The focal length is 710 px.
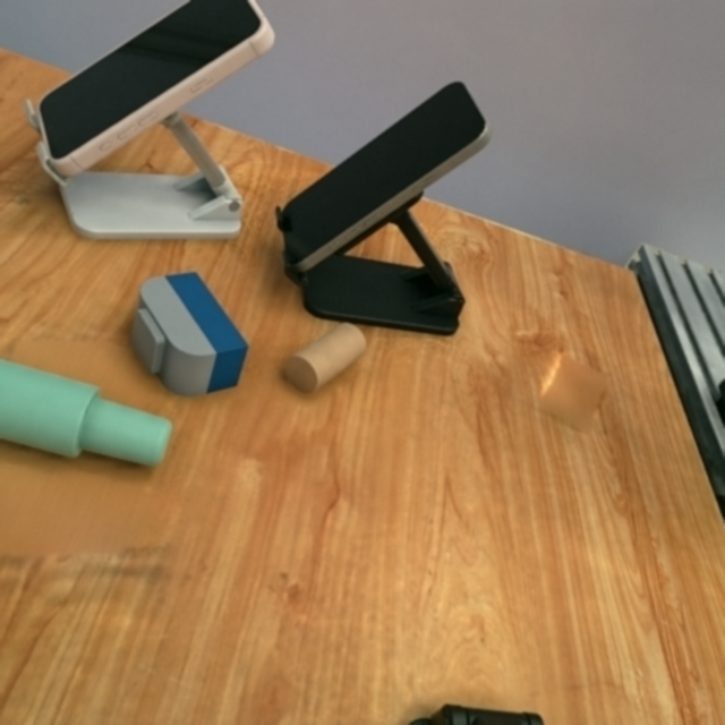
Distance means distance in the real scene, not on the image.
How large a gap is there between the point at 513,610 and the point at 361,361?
0.173m

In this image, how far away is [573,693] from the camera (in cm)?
32.6

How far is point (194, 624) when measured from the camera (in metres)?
0.292

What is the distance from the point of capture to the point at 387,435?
0.407 meters

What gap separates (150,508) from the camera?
324mm

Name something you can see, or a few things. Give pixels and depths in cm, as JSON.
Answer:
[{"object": "white phone stand", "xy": [119, 218], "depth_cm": 46.0}, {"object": "black phone stand", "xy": [327, 291], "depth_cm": 47.6}, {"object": "pink edged phone", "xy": [203, 32], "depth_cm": 40.8}, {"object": "mint green tube", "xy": [75, 407], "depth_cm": 31.1}, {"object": "small wooden cylinder", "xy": [327, 360], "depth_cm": 40.3}]

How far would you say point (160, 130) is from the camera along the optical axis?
0.571 meters

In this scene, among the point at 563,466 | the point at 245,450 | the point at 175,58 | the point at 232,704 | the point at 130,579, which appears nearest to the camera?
the point at 232,704

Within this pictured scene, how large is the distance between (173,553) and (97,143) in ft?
0.765

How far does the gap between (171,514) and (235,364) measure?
0.090 metres

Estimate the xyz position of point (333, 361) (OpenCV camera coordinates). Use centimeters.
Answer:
(-1.7, 0.0, 40.7)

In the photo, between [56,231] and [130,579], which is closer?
[130,579]

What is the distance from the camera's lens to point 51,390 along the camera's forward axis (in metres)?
0.312

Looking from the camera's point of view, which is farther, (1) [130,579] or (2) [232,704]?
(1) [130,579]

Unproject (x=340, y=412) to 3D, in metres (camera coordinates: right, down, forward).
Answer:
(-0.013, 0.029, 0.408)

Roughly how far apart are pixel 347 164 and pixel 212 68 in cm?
10.7

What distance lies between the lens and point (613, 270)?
654 mm

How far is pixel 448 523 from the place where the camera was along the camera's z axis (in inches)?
14.73
